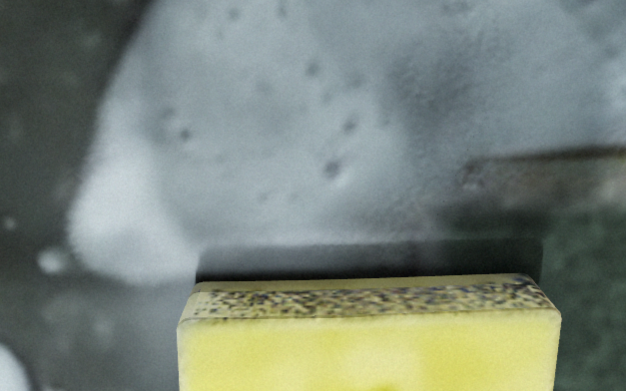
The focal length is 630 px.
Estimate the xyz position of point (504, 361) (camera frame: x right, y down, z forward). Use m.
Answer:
(0.043, 0.037, 0.140)

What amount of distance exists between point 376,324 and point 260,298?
0.028 meters

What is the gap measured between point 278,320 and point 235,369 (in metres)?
0.015

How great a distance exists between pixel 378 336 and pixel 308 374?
0.059 ft

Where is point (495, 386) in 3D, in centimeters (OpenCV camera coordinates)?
(4.1, 4.3, 14.2)

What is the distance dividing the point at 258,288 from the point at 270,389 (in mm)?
24

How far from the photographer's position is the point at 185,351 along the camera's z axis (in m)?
0.139

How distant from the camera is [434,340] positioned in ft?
0.455

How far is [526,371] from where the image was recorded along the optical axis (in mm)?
141

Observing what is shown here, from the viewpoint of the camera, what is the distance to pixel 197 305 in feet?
0.474

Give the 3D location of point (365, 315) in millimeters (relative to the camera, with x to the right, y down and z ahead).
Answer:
(12, 26, 138)

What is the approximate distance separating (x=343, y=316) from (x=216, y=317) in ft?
0.092

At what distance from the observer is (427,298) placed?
145 millimetres

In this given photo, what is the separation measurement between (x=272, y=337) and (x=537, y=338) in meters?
0.058

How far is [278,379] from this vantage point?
0.461 feet

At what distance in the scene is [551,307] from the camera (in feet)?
0.455

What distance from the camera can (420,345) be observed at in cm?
13.9

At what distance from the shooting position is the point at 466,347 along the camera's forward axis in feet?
0.456
